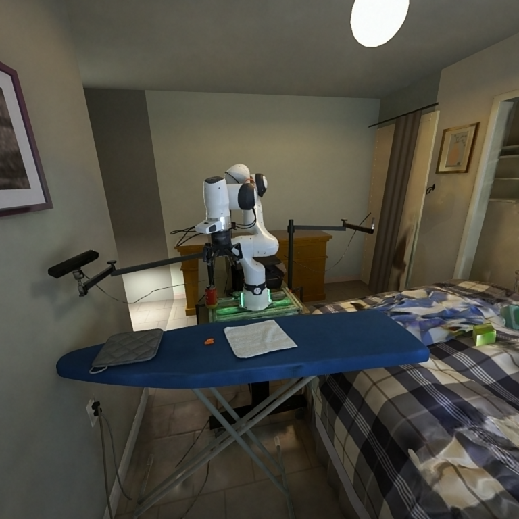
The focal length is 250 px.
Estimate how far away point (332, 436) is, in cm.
111.3
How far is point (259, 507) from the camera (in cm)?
120.2
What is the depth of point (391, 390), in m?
0.97
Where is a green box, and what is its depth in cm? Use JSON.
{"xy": [484, 337], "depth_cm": 111.8}
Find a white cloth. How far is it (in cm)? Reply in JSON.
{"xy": [246, 335], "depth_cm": 101.4}
